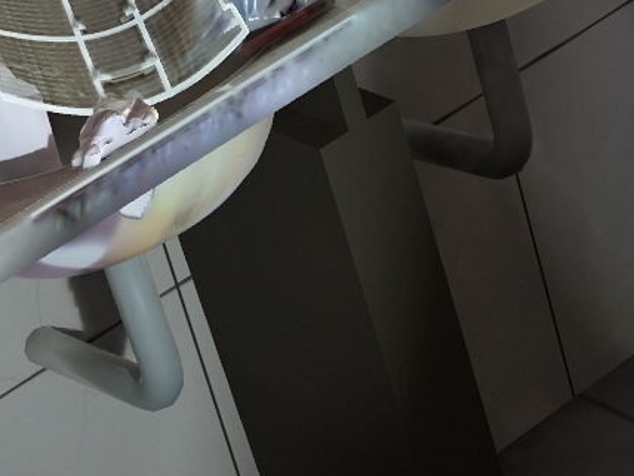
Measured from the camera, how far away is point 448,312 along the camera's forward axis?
9.568ft

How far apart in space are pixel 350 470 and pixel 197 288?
271 mm

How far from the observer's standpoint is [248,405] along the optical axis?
321.7cm

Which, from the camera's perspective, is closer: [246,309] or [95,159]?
[95,159]

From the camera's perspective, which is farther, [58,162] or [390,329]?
[390,329]

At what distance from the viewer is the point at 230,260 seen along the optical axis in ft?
10.006

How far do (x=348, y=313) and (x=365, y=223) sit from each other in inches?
4.72

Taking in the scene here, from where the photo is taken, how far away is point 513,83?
2971 mm

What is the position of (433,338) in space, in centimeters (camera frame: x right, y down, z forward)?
(12.0, 10.4, 291.4)

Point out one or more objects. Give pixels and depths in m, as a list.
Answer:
- dark red stick (304, 15): 2.556 m
- crumpled white brown cloth (99, 137): 2.447 m

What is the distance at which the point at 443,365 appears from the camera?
2.933 m

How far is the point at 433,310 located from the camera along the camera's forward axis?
2903 millimetres

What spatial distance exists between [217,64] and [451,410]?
632 mm

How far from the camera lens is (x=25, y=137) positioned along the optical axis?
251.3 cm

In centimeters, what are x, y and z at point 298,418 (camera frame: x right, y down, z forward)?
(-2.1, 20.1, 312.5)

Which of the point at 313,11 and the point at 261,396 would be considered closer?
the point at 313,11

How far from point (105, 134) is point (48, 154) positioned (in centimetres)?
10.3

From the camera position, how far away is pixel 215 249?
3.066 meters
